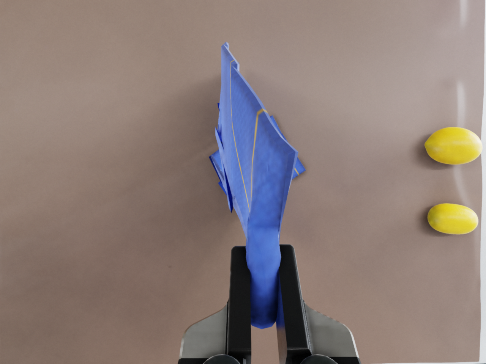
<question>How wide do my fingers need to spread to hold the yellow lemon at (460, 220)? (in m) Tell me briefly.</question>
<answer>Measured across, the yellow lemon at (460, 220) comes to 0.054 metres.</answer>
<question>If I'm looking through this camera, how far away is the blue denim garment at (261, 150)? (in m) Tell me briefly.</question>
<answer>The blue denim garment at (261, 150) lies at roughly 0.113 metres from the camera.</answer>
